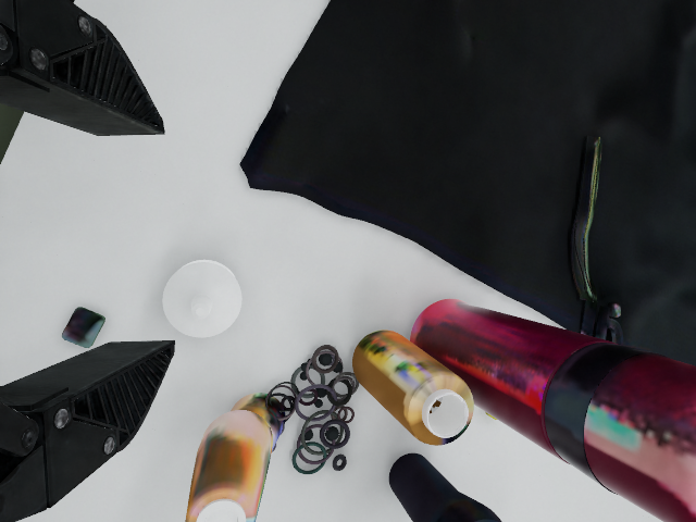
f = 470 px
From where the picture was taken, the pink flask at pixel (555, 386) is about 228 millimetres away.
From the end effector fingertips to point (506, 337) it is 201 millimetres.
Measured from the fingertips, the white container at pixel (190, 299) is 101 millimetres away.
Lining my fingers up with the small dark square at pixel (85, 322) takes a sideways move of 107 millimetres to the left.
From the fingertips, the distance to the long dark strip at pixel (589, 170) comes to 378 millimetres.
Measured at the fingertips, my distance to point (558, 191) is 351 millimetres.
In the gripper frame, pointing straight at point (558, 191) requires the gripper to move up.
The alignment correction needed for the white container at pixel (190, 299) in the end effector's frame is 24 millimetres to the left and 33 millimetres down.
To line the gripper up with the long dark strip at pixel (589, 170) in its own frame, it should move 276 millimetres to the right and 63 millimetres up.
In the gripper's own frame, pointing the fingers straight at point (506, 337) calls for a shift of 166 millimetres to the right and 55 millimetres down.
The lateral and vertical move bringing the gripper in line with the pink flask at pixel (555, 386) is 176 millimetres to the right and 66 millimetres down.
